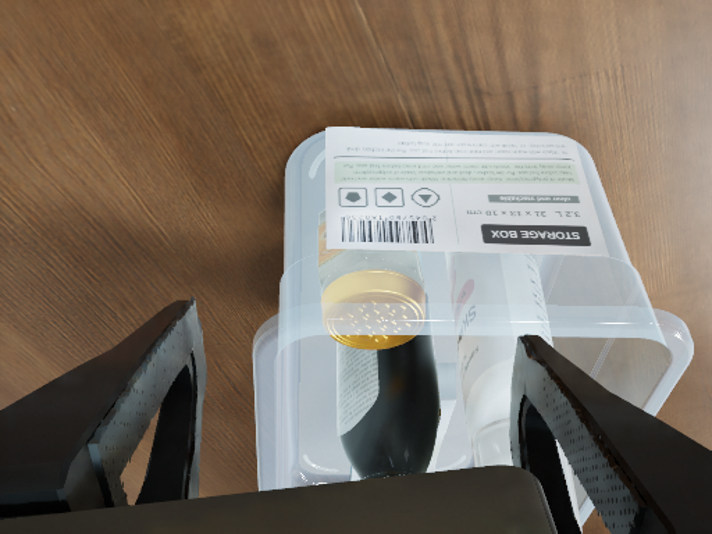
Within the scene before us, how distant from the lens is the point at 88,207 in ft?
1.12

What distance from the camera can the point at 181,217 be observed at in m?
0.35

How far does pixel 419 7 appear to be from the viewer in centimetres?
27.4

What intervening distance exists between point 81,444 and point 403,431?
248mm

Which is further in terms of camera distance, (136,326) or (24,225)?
(136,326)

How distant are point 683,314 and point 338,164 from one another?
8.35 inches

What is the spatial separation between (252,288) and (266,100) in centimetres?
11.0

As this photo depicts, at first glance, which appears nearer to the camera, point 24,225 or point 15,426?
point 15,426

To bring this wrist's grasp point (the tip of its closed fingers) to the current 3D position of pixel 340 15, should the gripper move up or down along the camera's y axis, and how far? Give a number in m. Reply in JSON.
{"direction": "up", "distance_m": 0.094}

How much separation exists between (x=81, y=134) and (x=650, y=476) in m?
0.26

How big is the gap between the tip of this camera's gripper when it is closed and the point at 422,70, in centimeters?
14.9

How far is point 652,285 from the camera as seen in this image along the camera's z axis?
392 mm

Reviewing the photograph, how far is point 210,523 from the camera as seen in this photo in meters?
0.09

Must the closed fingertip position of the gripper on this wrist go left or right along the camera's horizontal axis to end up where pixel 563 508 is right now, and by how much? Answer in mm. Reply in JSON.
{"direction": "right", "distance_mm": 36}

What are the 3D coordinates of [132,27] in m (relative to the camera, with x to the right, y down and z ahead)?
(-0.073, -0.078, 0.277)

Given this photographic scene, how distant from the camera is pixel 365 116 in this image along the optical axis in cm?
30.8

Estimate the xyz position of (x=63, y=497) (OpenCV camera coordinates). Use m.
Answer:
(-0.031, 0.025, 0.091)

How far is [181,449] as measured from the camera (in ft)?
0.50

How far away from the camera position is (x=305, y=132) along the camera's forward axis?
0.31 m

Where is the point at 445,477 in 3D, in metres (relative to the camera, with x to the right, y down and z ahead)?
(0.009, 0.022, 0.090)

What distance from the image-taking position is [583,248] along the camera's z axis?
271 mm

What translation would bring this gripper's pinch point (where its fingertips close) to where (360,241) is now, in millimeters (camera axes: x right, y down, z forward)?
(1, -21, 98)

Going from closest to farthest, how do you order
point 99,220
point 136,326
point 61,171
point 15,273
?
point 61,171 < point 99,220 < point 15,273 < point 136,326

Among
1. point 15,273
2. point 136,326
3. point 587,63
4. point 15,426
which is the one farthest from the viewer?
point 136,326

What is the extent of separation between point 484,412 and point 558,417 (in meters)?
0.15

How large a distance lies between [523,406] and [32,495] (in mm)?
95

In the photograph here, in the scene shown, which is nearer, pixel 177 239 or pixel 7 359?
pixel 177 239
